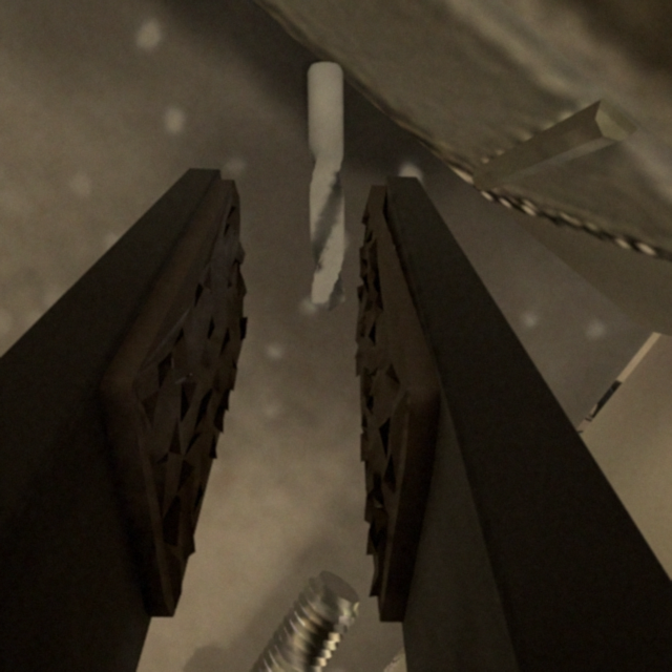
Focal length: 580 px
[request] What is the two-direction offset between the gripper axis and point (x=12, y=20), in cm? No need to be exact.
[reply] left by 4, up by 3
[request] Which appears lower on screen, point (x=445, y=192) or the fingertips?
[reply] the fingertips
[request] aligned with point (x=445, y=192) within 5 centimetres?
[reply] yes
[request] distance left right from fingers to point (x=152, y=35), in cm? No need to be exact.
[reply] left by 2
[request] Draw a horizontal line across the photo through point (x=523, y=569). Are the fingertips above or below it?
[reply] above
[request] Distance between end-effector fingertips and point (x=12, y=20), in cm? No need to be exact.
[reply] 6
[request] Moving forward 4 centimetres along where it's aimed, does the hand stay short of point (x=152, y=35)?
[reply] no
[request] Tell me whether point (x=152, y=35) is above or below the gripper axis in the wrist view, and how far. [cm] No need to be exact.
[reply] up by 3
